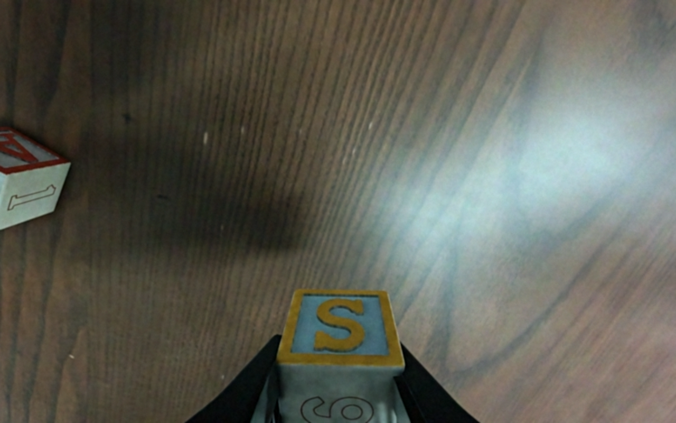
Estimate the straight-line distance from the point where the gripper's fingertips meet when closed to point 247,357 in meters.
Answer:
0.11

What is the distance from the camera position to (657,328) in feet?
0.54

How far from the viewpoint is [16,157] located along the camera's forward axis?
0.399 ft

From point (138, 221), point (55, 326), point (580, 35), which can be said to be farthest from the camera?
point (55, 326)

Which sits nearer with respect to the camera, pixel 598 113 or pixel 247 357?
pixel 598 113

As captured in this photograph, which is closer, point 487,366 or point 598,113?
point 598,113

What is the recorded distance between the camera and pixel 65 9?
0.12 m

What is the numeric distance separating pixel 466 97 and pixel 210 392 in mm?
221

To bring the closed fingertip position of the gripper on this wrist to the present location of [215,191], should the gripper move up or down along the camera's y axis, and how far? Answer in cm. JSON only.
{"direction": "up", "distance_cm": 5.2}

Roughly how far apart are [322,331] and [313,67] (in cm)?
10.4

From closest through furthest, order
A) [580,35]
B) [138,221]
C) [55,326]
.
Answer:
[580,35] < [138,221] < [55,326]

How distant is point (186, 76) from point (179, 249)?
85mm

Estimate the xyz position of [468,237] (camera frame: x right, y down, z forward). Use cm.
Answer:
(6.6, 1.3, 14.8)

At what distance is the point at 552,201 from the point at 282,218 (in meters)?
0.13

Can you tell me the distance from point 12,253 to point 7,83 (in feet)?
0.29

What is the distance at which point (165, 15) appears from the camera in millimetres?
119

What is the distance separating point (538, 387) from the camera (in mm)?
180

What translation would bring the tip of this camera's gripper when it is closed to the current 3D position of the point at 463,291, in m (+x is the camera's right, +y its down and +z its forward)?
(0.067, 0.001, 0.072)

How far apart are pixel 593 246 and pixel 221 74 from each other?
0.647 ft

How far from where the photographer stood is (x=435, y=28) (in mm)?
119

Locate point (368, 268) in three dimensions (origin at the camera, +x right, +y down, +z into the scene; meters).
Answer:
(0.016, 0.030, 0.155)

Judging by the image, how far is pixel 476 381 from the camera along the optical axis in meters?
0.18

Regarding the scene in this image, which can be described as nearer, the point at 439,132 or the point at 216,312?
the point at 439,132

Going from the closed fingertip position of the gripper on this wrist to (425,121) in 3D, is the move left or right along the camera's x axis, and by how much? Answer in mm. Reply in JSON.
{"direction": "right", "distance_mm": 38}

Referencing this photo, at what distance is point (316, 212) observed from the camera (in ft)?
0.48

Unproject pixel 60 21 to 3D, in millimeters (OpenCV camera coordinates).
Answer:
(-114, -78, 120)

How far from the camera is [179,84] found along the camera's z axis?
127mm
